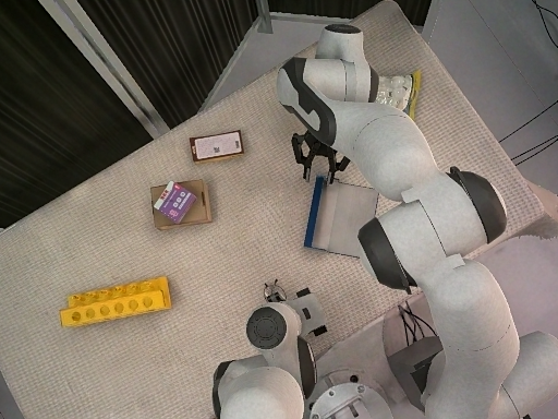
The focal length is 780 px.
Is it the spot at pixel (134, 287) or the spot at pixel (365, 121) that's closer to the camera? spot at pixel (365, 121)
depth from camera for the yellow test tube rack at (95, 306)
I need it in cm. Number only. 158.8
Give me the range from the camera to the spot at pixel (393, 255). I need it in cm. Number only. 108.3
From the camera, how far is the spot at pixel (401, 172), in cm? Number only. 109.2
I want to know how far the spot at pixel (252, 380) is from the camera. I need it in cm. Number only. 103.9
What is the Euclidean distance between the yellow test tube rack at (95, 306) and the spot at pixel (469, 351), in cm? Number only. 80.5
